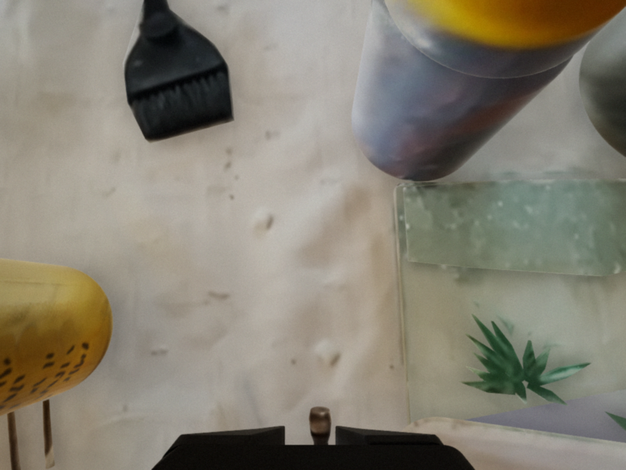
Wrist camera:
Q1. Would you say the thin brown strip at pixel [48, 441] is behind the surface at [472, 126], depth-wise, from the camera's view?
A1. yes

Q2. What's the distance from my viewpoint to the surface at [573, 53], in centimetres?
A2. 9.6

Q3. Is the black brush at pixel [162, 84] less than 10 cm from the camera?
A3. no

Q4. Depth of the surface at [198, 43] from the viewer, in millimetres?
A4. 193

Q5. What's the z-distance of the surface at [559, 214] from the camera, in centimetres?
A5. 17.8

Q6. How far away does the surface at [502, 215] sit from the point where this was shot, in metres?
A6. 0.178

